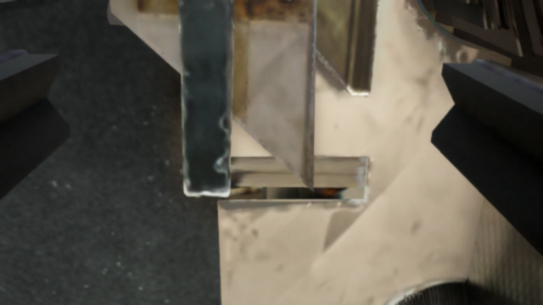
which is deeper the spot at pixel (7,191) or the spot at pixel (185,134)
The spot at pixel (185,134).

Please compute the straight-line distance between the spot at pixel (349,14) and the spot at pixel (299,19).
0.02 m.

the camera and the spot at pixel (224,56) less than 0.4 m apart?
Yes.

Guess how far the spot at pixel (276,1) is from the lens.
0.19 m.

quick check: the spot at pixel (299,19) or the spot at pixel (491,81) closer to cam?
The spot at pixel (491,81).

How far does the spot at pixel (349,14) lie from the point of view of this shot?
0.20 m.

